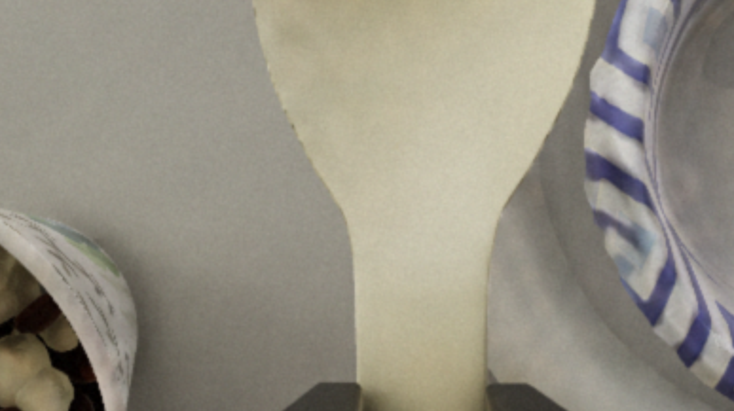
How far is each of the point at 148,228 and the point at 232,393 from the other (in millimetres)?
48

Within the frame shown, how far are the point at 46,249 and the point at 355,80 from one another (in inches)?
4.26

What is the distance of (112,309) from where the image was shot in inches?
9.19

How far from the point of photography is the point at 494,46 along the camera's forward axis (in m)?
0.119

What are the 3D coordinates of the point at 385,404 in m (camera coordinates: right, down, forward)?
(0.002, 0.018, 0.102)

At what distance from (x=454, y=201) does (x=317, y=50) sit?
0.073 ft

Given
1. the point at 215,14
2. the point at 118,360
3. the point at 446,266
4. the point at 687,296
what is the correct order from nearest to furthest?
the point at 446,266 → the point at 118,360 → the point at 687,296 → the point at 215,14

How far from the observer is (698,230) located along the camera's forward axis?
0.297 meters

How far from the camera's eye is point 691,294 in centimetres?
26.1

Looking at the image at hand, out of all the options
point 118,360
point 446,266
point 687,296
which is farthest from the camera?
point 687,296

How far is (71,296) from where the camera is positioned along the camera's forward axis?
0.582ft

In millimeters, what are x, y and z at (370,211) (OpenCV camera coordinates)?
(0, 1, 109)

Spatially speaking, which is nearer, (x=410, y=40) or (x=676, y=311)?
(x=410, y=40)

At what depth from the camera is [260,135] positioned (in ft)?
0.960

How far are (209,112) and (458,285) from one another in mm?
196

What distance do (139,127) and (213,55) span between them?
2.7 cm

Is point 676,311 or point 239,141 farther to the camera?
point 239,141

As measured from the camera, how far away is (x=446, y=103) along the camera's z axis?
0.118 meters

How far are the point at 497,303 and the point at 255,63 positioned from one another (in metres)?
0.088

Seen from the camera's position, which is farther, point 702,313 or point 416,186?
point 702,313

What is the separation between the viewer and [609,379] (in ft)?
0.951

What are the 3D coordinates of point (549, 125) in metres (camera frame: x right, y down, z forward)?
(0.018, -0.008, 0.110)

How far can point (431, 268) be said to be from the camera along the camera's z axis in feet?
0.346
